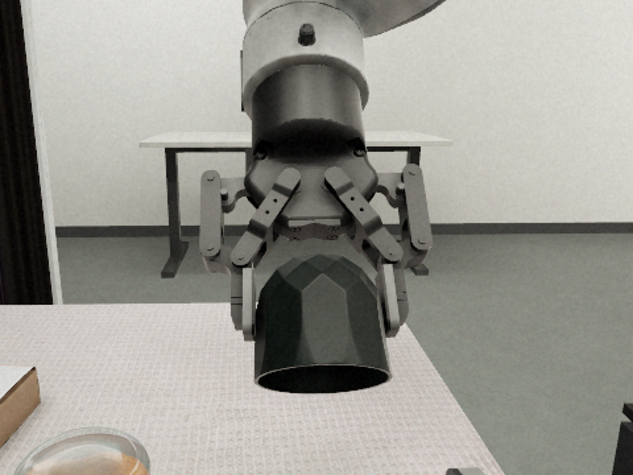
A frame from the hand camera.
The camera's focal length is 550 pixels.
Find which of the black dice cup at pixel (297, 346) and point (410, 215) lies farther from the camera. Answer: Point (410, 215)
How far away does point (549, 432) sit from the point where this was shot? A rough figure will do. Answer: Approximately 1.70 metres
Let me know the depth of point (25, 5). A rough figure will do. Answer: Approximately 0.96 metres
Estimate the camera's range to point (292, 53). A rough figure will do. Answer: Approximately 0.35 metres
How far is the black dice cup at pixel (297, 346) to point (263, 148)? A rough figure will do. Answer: Approximately 0.14 metres
